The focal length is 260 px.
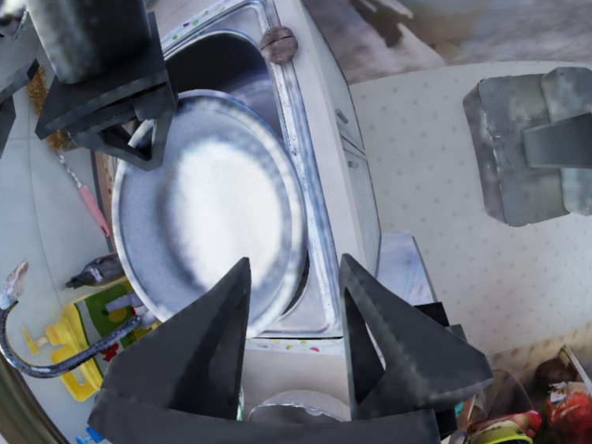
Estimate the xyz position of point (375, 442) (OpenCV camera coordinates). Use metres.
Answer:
(0.014, 0.038, 0.032)

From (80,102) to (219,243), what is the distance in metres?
0.151

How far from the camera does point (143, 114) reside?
102 mm

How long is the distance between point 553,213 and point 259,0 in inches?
40.24

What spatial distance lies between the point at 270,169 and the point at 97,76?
12.3 centimetres

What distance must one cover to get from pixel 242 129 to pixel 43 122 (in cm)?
11.9

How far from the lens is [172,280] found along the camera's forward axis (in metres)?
0.198

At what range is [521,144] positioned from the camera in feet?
1.939

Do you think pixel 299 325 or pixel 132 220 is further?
pixel 299 325

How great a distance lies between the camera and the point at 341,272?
0.364 ft

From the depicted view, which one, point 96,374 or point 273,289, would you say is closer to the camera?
point 273,289

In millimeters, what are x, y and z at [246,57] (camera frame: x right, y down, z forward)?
(-86, -285, 384)

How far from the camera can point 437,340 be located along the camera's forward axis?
5.0 centimetres

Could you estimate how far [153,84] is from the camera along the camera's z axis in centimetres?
8.5

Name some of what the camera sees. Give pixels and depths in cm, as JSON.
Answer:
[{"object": "small dark bottle", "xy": [108, 269], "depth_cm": 37.9}, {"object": "pink handled long brush", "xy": [97, 215], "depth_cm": 40.8}, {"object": "grey tap handle", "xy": [130, 300], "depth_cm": 35.8}]

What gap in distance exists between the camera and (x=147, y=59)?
87mm

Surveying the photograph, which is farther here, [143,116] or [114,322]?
[114,322]

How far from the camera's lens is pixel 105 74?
0.081 m
